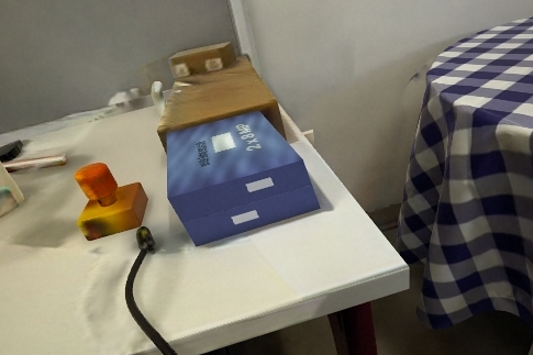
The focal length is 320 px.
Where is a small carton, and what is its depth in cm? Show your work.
Pixel: (201, 57)
Edges: (169, 66), (235, 53)
Span in pixels = sqrt((235 - 169)^2 + (66 - 53)^2) = 67 px
True span: about 17.2 cm
Distance = focal length * true span / span in pixels = 320 * 17.2 / 67 = 82.1 cm
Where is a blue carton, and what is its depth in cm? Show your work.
Pixel: (242, 169)
Edges: (167, 180), (288, 144)
Span in pixels = sqrt((288 - 167)^2 + (180 - 144)^2) = 126 px
True span: about 14.7 cm
Distance = focal length * true span / span in pixels = 320 * 14.7 / 126 = 37.3 cm
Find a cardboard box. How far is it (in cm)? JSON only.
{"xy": [209, 98], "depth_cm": 59.6}
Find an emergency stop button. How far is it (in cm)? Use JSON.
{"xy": [129, 213], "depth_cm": 40.0}
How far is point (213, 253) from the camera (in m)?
0.34
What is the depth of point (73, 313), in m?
0.31
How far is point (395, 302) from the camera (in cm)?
105.1
